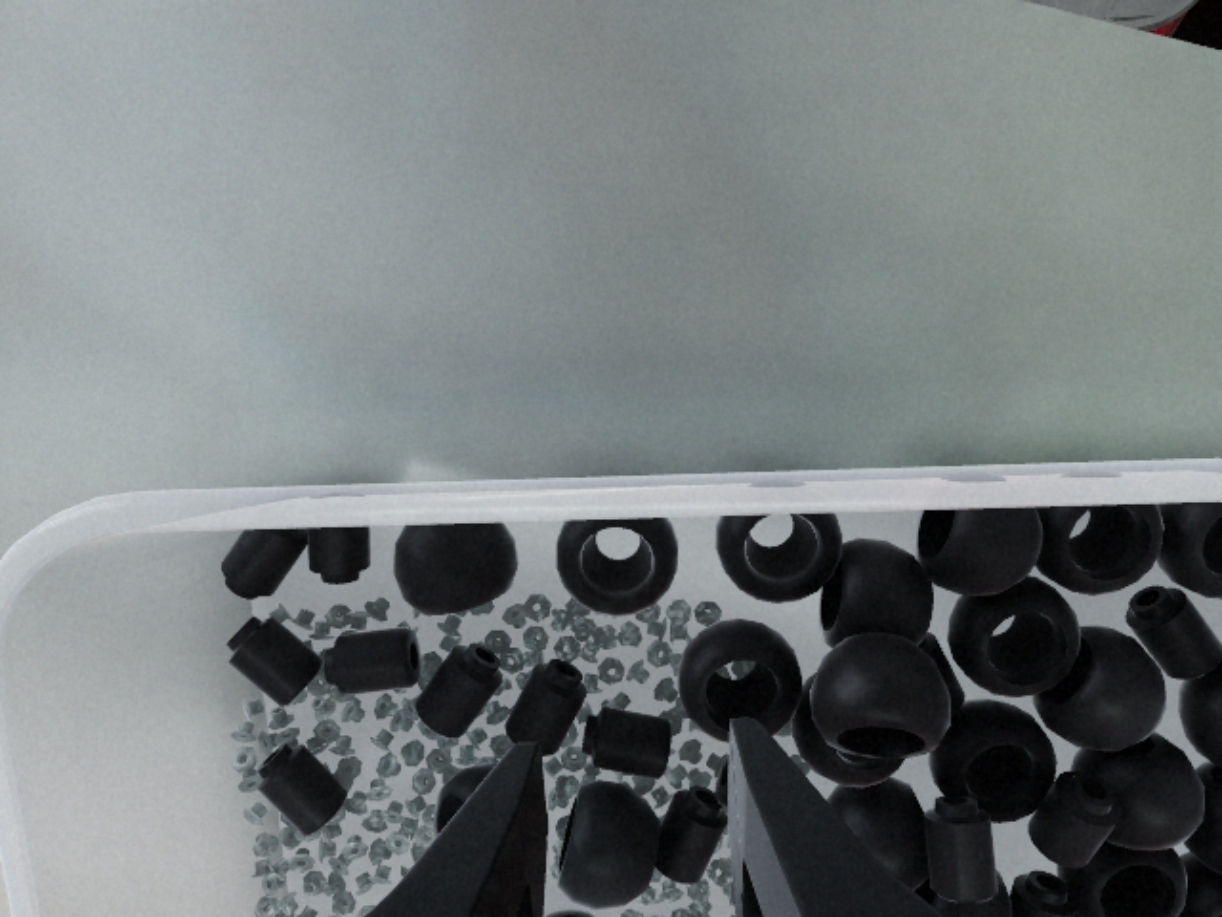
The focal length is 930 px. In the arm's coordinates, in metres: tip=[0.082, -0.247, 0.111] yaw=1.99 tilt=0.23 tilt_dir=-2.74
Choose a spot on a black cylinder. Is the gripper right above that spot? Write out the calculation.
Black cylinder: pixel (560, 692)
Spot straight below the gripper: (636, 635)
Gap right in the image ≈ -0.011 m
Gap up in the image ≈ -0.003 m
Image right, in the arm's axes = (cos(yaw), sin(yaw)) = (cos(1.99), sin(1.99)) = (-0.407, 0.913)
Image up, in the arm's axes = (-sin(yaw), cos(yaw)) = (-0.913, -0.407)
Move = gap right · image right + gap up · image up = -0.011 · (-0.407, 0.913) + (-0.003) · (-0.913, -0.407) = (0.007, -0.009) m
New position = tip + move = (0.082, -0.247) + (0.007, -0.009) = (0.089, -0.256) m
Length of the move = √(0.007² + (-0.009)²) = 0.011 m
Lined up (within 0.02 m)? 0.011 < 0.02, so yes
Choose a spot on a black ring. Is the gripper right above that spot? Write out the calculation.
Black ring: pixel (602, 597)
Spot straight below the gripper: (636, 635)
Gap right in the image ≈ -0.005 m
Gap up in the image ≈ 0.012 m
Image right, in the arm's axes = (cos(yaw), sin(yaw)) = (cos(1.99), sin(1.99)) = (-0.407, 0.913)
Image up, in the arm's axes = (-sin(yaw), cos(yaw)) = (-0.913, -0.407)
Move = gap right · image right + gap up · image up = -0.005 · (-0.407, 0.913) + 0.012 · (-0.913, -0.407) = (-0.009, -0.009) m
New position = tip + move = (0.082, -0.247) + (-0.009, -0.009) = (0.073, -0.256) m
Length of the move = √((-0.009)² + (-0.009)²) = 0.013 m
Lined up (within 0.02 m)? 0.013 < 0.02, so yes
